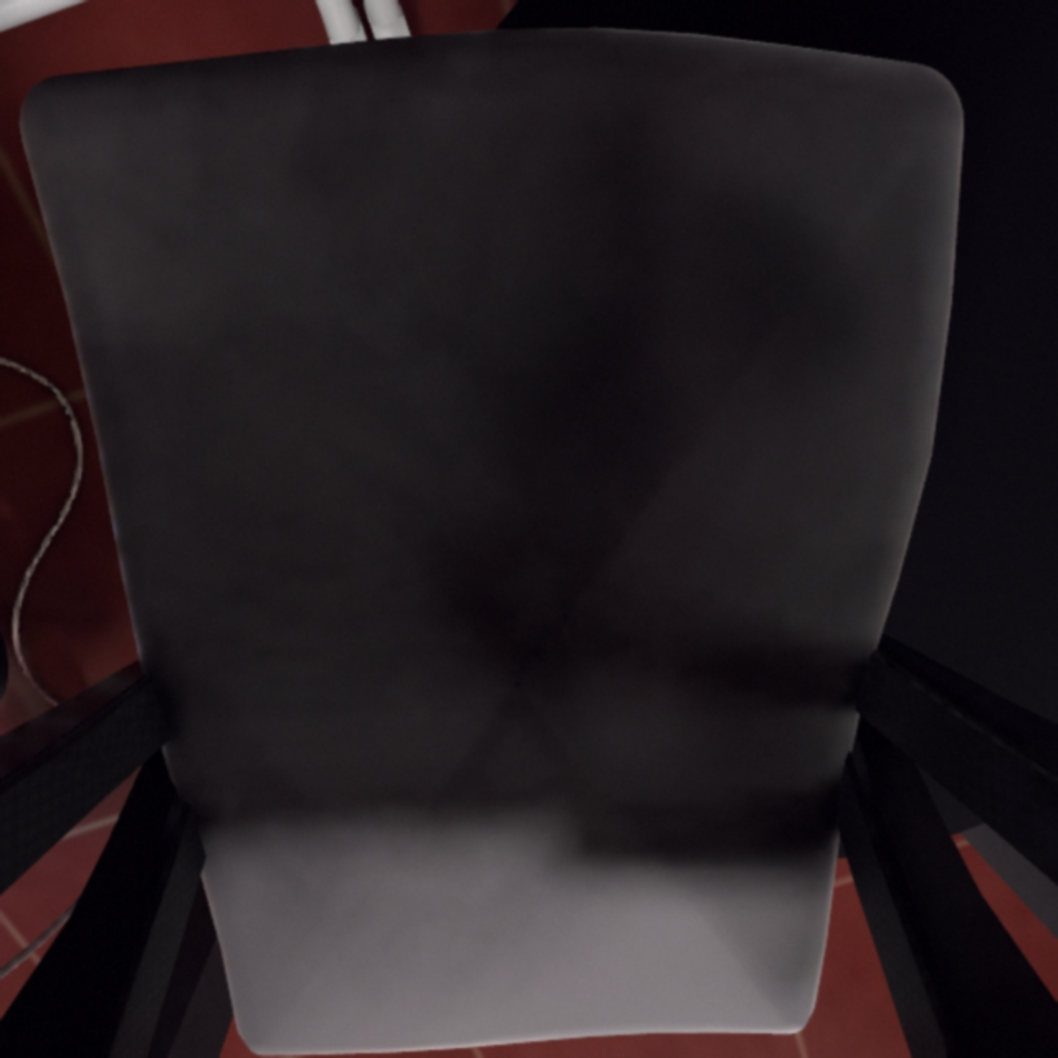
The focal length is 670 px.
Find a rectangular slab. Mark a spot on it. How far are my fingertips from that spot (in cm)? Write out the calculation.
Where the fingertips would meet: pixel (519, 661), depth ≈ 10.0 cm
Rectangular slab: pixel (645, 455), depth ≈ 7.4 cm
Ahead = object depth − fingertip depth = 7.4 − 10.0 = -2.6 cm
Right of the fingertips ≈ 1.4 cm
Down from the fingertips ≈ -2.8 cm
Distance = √(ahead² + right² + down²) = √((-2.6)² + 1.4² + (-2.8)²) = 4.1 cm
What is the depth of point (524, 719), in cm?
8.5
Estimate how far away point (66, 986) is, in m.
0.075
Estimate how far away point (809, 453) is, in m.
0.074
